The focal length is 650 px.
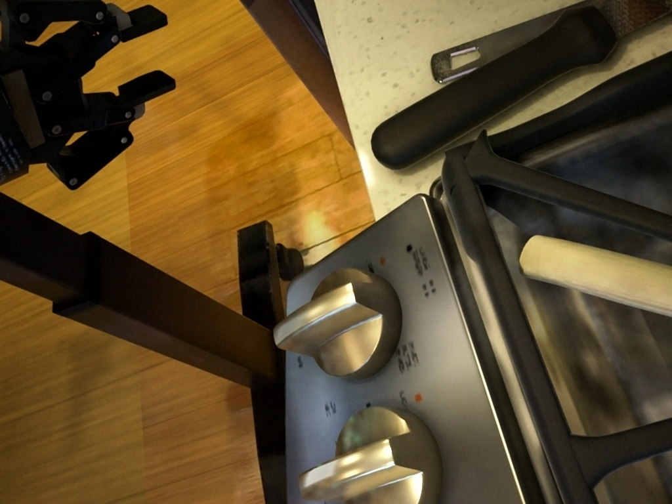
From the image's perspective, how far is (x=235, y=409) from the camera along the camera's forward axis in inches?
55.24

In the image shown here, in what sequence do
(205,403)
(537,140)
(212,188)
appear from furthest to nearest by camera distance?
(212,188), (205,403), (537,140)

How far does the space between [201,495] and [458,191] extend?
1243mm

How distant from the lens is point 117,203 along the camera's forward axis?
1.798m

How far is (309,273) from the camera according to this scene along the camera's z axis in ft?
1.172

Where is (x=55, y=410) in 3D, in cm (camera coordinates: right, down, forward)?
(-69.4, 39.2, 161.2)

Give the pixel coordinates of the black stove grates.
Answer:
[622, 90]

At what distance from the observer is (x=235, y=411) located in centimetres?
140.1

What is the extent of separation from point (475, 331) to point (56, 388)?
1.590 metres

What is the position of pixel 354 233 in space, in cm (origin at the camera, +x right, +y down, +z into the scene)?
(4.1, -4.1, 144.4)

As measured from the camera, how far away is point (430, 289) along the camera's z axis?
0.297m

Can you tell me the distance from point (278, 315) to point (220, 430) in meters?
0.319

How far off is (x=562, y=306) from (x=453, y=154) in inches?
3.52

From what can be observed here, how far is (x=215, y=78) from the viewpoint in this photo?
1823 mm

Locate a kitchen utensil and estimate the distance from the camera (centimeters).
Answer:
[469,96], 33.7 centimeters

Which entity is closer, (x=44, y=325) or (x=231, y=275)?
(x=231, y=275)

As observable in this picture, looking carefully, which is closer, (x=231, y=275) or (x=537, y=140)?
(x=537, y=140)

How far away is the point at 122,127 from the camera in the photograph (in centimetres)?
46.9

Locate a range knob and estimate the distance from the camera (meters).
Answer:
[365, 331], 0.298 meters

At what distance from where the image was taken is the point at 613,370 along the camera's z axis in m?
0.304
